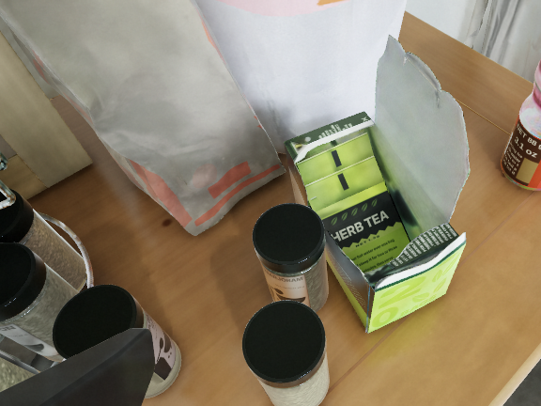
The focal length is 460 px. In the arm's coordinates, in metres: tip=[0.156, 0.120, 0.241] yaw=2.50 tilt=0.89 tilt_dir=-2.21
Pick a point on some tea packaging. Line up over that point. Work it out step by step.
Tea packaging: at (358, 172)
Spot straight below the gripper: below the image
Error right in the image ~ 0.011 m
Error up in the image ~ 0.196 m
Image right, in the arm's axes = (cos(yaw), sin(yaw)) = (cos(2.50), sin(2.50)) = (-0.801, 0.598)
Image up, in the arm's axes = (-sin(yaw), cos(yaw)) = (-0.598, -0.801)
Move = error right * image right + error up * image up = 0.011 * (-0.801, 0.598) + 0.196 * (-0.598, -0.801) = (-0.126, -0.150) m
Target = tip + move = (0.156, 0.120) + (-0.126, -0.150) = (0.030, -0.030) m
Distance to move = sqrt((-0.126)**2 + (-0.150)**2) = 0.196 m
Already lined up (within 0.02 m)? 0.196 >= 0.02, so no
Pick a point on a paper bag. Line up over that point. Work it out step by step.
Paper bag: at (187, 85)
Spot straight below the gripper: below the image
Error right in the image ~ -0.102 m
Error up in the image ~ 0.203 m
Image right, in the arm's axes = (cos(yaw), sin(yaw)) = (cos(2.50), sin(2.50)) = (-0.801, 0.598)
Image up, in the arm's axes = (-sin(yaw), cos(yaw)) = (-0.598, -0.801)
Move = error right * image right + error up * image up = -0.102 * (-0.801, 0.598) + 0.203 * (-0.598, -0.801) = (-0.040, -0.224) m
Target = tip + move = (0.156, 0.120) + (-0.040, -0.224) = (0.116, -0.104) m
Distance to move = sqrt((-0.040)**2 + (-0.224)**2) = 0.228 m
Already lined up (within 0.02 m)? 0.228 >= 0.02, so no
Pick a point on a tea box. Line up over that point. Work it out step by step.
Tea box: at (426, 146)
Spot straight below the gripper: below the image
Error right in the image ~ 0.050 m
Error up in the image ~ 0.155 m
Image right, in the arm's axes = (cos(yaw), sin(yaw)) = (cos(2.50), sin(2.50)) = (-0.801, 0.598)
Image up, in the arm's axes = (-sin(yaw), cos(yaw)) = (-0.598, -0.801)
Move = error right * image right + error up * image up = 0.050 * (-0.801, 0.598) + 0.155 * (-0.598, -0.801) = (-0.133, -0.094) m
Target = tip + move = (0.156, 0.120) + (-0.133, -0.094) = (0.023, 0.026) m
Distance to move = sqrt((-0.133)**2 + (-0.094)**2) = 0.163 m
Already lined up (within 0.02 m)? 0.163 >= 0.02, so no
